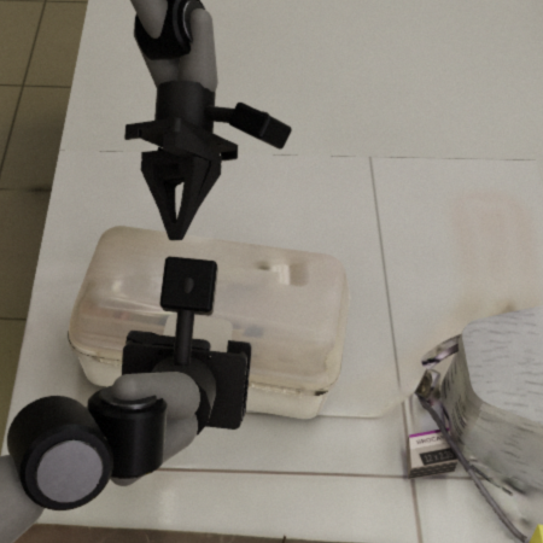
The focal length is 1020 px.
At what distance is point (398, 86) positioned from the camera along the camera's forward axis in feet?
4.897

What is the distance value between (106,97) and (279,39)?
29.1 cm

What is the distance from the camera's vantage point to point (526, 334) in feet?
3.436

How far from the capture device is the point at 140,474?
0.721 meters

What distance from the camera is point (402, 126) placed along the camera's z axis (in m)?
1.430

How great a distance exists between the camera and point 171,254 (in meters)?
1.072

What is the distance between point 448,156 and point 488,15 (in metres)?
0.358

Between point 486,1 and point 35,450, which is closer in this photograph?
point 35,450

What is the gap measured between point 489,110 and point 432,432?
0.587 meters

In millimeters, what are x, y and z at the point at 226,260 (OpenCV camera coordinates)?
(-48, -12, 1069)

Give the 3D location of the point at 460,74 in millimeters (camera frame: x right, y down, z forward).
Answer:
(276, -289, 1519)

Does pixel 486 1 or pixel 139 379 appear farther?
pixel 486 1

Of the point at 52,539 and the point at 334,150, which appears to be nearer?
the point at 52,539

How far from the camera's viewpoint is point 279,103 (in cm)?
145.4

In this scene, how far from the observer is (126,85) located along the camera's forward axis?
1469 millimetres

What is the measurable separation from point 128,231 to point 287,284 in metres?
0.186

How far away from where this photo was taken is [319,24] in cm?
159.3
